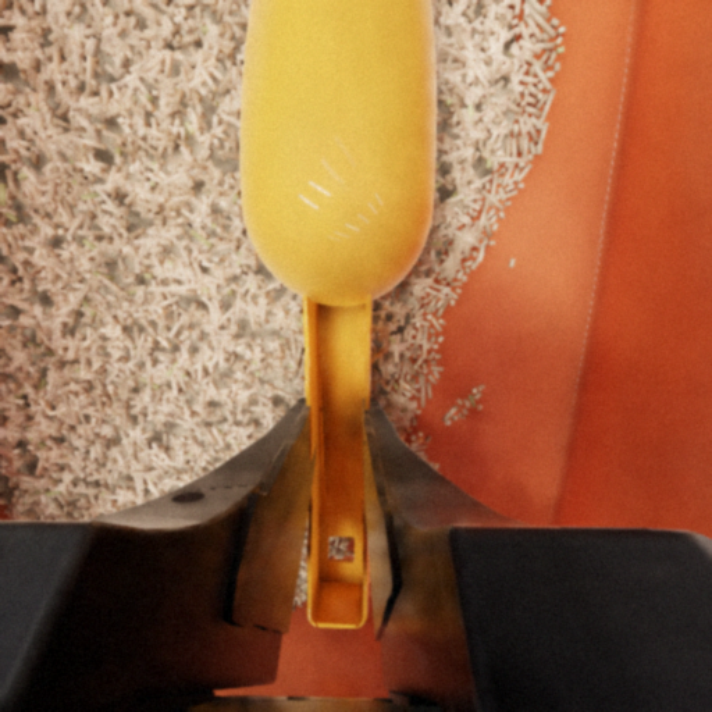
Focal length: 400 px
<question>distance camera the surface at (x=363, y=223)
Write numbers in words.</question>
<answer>Ninety-two millimetres.</answer>
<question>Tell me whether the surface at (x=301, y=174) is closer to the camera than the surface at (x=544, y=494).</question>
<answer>Yes.</answer>
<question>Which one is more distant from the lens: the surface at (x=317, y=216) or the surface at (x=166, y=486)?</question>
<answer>The surface at (x=166, y=486).</answer>
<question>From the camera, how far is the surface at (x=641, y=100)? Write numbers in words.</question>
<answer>One hundred twenty-seven millimetres.</answer>
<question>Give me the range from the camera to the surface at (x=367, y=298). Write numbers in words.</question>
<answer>One hundred nineteen millimetres.</answer>
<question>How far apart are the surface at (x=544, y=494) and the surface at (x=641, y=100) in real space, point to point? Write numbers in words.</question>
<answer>One hundred forty-seven millimetres.</answer>
